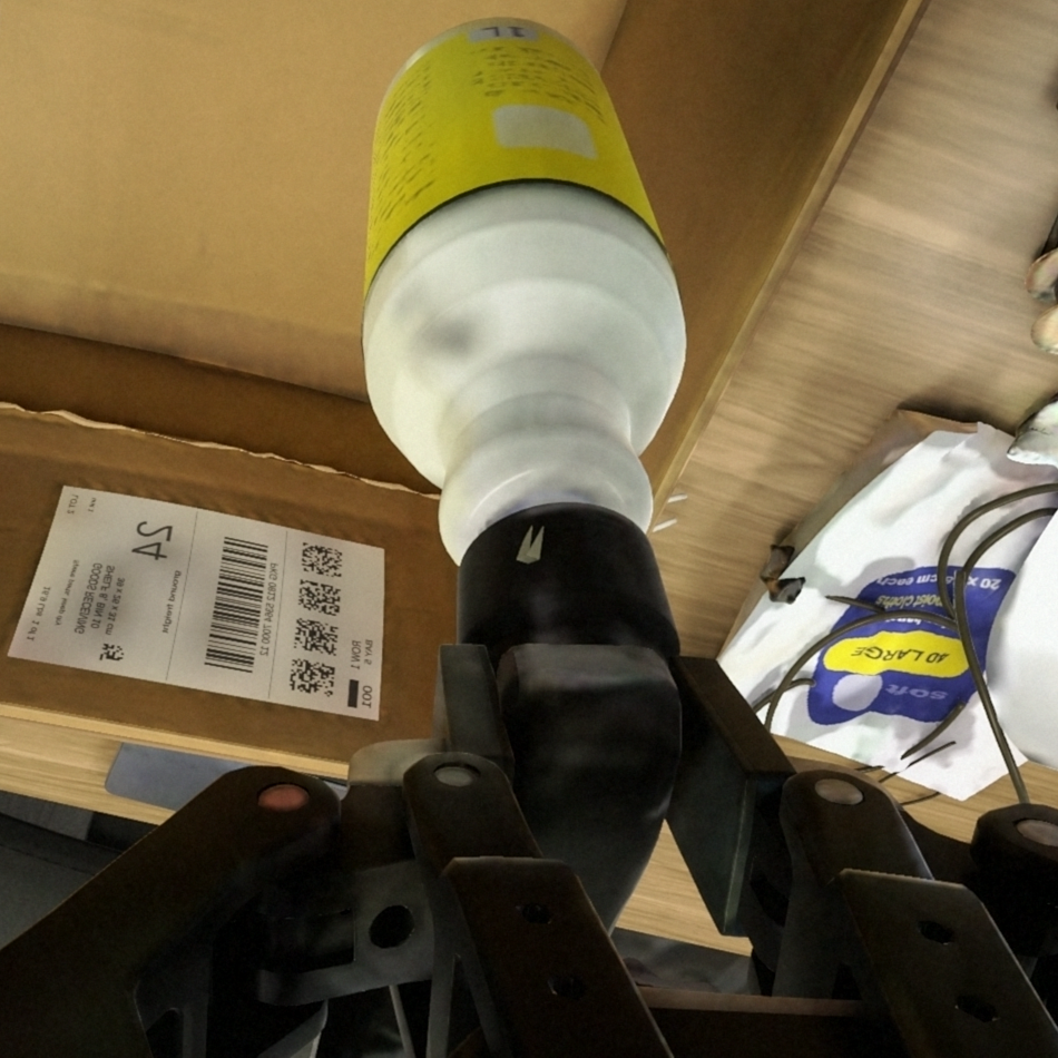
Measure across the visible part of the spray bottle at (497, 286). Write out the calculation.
True span ≈ 6.2 cm
Endpoints: (363, 310), (670, 257)
Span in pixels = √((670 − 363)² + (310 − 257)²) = 312 px
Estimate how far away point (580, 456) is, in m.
0.186
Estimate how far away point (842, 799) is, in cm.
12.1
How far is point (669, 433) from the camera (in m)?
0.353
